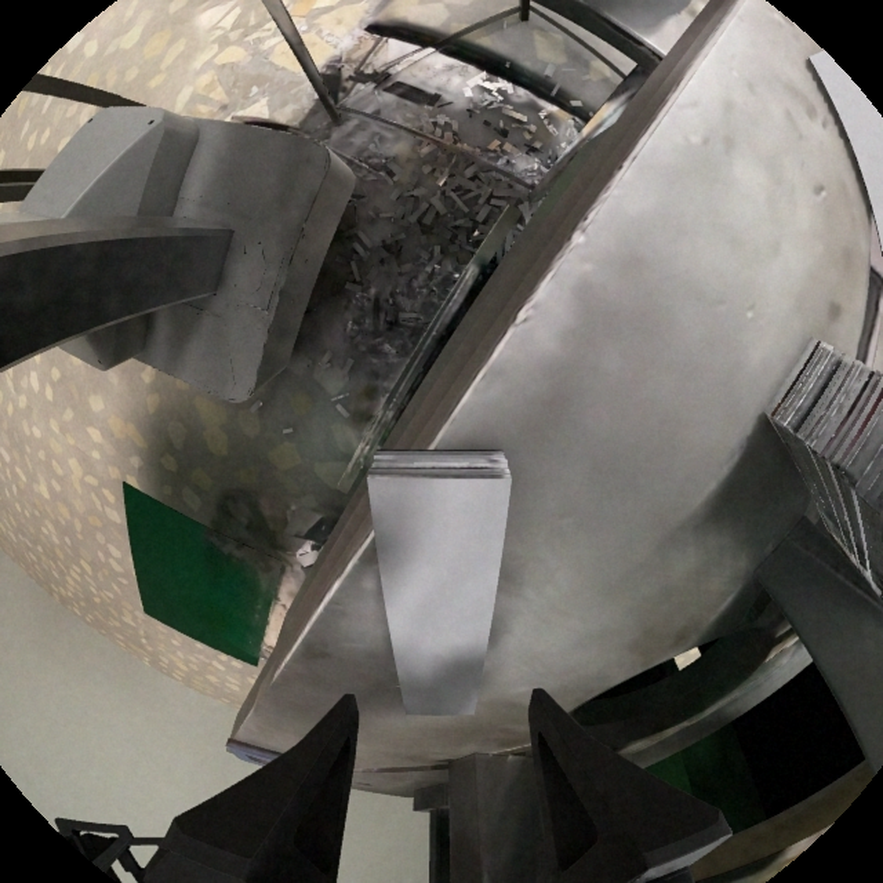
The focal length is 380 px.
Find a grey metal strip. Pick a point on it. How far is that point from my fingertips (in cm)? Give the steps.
Where the fingertips would meet: pixel (443, 705), depth ≈ 10.3 cm
Grey metal strip: pixel (442, 458), depth ≈ 10.4 cm
Forward = object depth - fingertip depth = 10.4 - 10.3 = 0.1 cm
Right of the fingertips ≈ 0.0 cm
Down from the fingertips ≈ -8.2 cm
Straight-line distance = sqrt(forward^2 + right^2 + down^2) = sqrt(0.1^2 + 0.0^2 + (-8.2)^2) = 8.2 cm
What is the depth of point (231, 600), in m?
1.310
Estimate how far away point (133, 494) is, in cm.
106.7
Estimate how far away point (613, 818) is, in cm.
3.9
